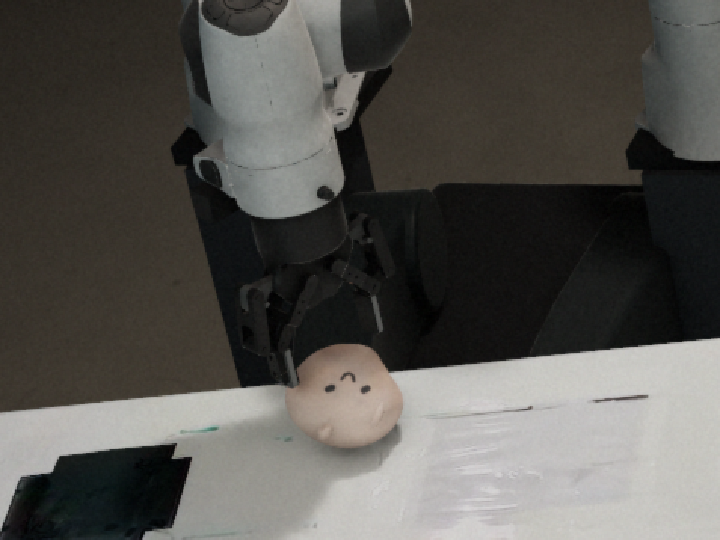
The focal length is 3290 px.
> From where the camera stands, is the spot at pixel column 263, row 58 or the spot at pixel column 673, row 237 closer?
It's the spot at pixel column 263, row 58.
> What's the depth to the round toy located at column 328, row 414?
Roughly 2.69 m.
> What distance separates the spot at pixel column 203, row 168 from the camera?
That's 2.65 m.
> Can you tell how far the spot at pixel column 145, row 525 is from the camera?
Around 2.70 m.
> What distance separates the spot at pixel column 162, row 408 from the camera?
It's roughly 2.85 m from the lens.
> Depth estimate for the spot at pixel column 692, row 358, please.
2.75 m.
